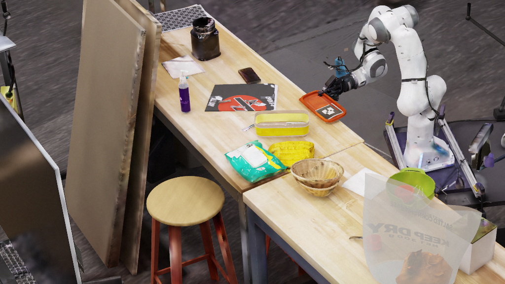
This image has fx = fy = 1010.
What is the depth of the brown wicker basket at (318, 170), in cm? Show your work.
Actual size ≈ 20.7 cm
Opposite edges: (290, 170), (342, 175)
Apparent size = √((342 − 290)² + (175 − 170)²) = 52 px
Depth = focal length × actual size / apparent size = 1010 × 20.7 / 52 = 402.1 cm
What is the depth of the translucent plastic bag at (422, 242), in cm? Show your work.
Actual size ≈ 35.6 cm
Opposite edges: (362, 223), (463, 256)
Apparent size = √((463 − 362)² + (256 − 223)²) = 106 px
Depth = focal length × actual size / apparent size = 1010 × 35.6 / 106 = 339.2 cm
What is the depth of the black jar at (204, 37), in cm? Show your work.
Actual size ≈ 20.8 cm
Opposite edges: (202, 17), (207, 60)
Apparent size = √((207 − 202)² + (60 − 17)²) = 43 px
Depth = focal length × actual size / apparent size = 1010 × 20.8 / 43 = 488.6 cm
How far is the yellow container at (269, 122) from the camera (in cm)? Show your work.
Actual size ≈ 23.3 cm
Opposite edges: (254, 123), (309, 123)
Apparent size = 309 − 254 = 55 px
Depth = focal length × actual size / apparent size = 1010 × 23.3 / 55 = 427.9 cm
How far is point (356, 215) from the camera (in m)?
3.865
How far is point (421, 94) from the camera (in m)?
4.151
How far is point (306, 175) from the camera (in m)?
4.053
